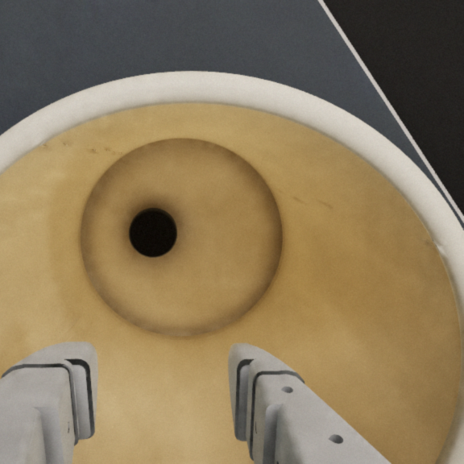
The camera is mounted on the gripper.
Grasp planning: width of the black disc? Tell me briefly.
=> Around 13 millimetres, I'd say.
How far into the scene is the black disc, counting from the camera? Tell me briefly.
=> Close to 172 millimetres.
